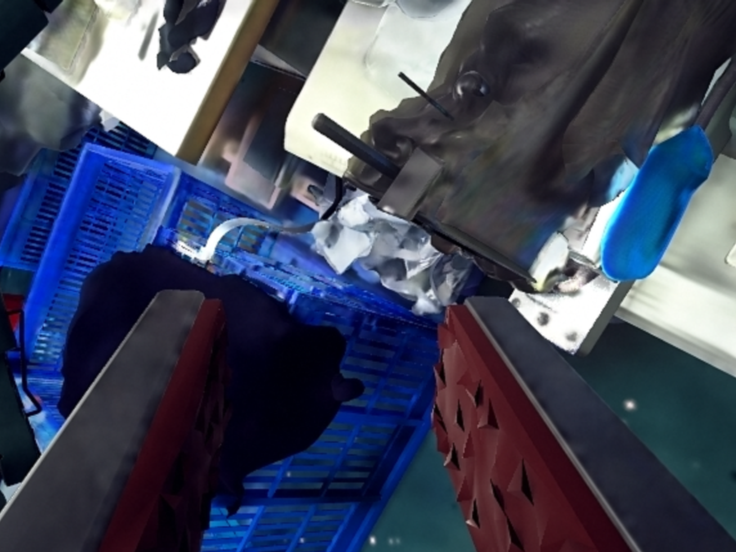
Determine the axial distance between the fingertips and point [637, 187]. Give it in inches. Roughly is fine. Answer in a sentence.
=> For the fingertips to be even with point [637, 187], the arm must advance 9 inches.
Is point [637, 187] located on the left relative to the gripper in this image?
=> Nope.
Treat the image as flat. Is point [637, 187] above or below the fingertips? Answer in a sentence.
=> In the image, point [637, 187] is above the fingertips.
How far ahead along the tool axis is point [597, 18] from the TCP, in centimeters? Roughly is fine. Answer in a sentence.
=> The approach depth from the fingertips to point [597, 18] is about 22 centimeters.
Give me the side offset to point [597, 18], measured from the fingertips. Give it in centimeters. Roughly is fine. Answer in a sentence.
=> The lateral offset of point [597, 18] from the gripper fingertips is 13 centimeters right.
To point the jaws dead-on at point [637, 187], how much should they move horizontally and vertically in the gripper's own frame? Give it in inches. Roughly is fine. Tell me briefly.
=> You'd move 7 inches right and 1 inch down.
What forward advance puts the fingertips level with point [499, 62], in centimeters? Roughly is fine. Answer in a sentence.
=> The gripper's remaining advance to be level with point [499, 62] is 24 centimeters.
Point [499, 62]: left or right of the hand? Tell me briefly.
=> Measured against the claw, point [499, 62] lies right.
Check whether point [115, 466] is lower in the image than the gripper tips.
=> Yep.
